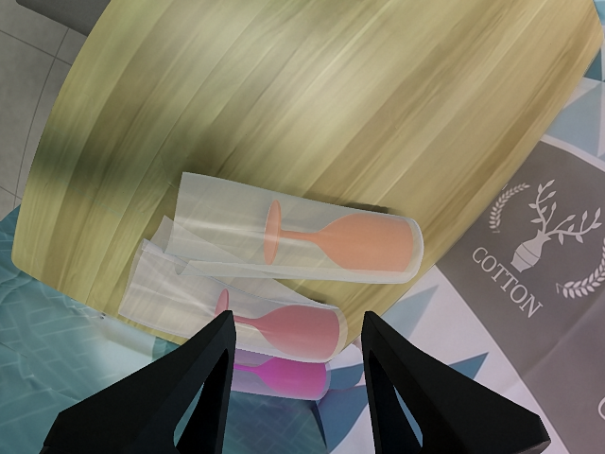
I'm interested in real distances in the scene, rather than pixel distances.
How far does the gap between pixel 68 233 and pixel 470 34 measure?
591 mm

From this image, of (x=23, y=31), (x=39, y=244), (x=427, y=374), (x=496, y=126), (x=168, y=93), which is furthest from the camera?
(x=23, y=31)

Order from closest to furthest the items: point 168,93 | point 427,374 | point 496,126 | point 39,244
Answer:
point 427,374, point 168,93, point 39,244, point 496,126

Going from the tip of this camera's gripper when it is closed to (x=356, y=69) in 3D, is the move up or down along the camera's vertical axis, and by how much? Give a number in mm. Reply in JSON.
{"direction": "up", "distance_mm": 214}

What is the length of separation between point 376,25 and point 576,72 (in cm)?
44.0

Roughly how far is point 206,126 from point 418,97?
0.841 ft

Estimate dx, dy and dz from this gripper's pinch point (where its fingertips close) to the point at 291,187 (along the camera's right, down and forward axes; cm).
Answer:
(-1.2, -8.4, 26.0)

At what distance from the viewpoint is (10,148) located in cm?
80.3

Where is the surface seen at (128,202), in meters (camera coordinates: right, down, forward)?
(-0.210, -0.029, 0.333)

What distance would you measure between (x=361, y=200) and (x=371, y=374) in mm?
326

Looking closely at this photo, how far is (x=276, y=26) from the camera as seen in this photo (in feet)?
0.897

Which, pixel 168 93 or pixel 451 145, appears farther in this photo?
pixel 451 145

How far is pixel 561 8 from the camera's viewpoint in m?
0.298

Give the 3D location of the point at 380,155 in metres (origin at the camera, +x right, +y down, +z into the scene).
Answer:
(0.099, -0.090, 0.377)

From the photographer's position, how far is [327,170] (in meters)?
0.372

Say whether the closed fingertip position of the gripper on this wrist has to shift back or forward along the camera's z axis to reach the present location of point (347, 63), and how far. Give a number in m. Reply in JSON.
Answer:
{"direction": "forward", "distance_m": 0.196}

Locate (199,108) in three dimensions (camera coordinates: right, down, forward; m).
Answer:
(-0.109, -0.126, 0.301)

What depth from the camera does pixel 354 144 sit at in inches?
14.24

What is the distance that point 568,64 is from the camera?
0.356 m

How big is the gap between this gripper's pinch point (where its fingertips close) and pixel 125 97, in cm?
30.1

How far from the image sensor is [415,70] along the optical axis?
1.073 ft

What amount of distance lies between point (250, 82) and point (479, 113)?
0.318m

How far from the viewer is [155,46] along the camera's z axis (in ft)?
0.837

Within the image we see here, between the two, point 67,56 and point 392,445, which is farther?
point 67,56

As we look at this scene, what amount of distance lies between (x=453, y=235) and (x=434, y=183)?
117 millimetres

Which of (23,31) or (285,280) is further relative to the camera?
(23,31)

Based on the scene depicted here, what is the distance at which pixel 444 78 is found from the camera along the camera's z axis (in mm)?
339
